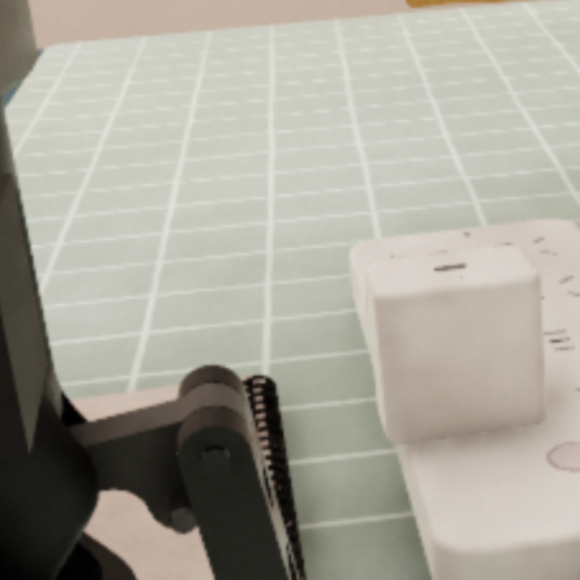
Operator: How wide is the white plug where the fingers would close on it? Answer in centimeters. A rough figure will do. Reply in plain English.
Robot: The true width of the white plug is 5 cm.
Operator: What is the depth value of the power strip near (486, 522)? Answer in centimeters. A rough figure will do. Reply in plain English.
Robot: Along the camera's viewing axis, the power strip near (486, 522) is 36 cm out.
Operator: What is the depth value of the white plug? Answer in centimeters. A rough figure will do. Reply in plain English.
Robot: From where the picture was taken, the white plug is about 39 cm away.
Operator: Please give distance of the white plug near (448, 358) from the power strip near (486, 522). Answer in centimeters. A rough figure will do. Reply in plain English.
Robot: The 3D distance between the white plug near (448, 358) and the power strip near (486, 522) comes to 5 cm.
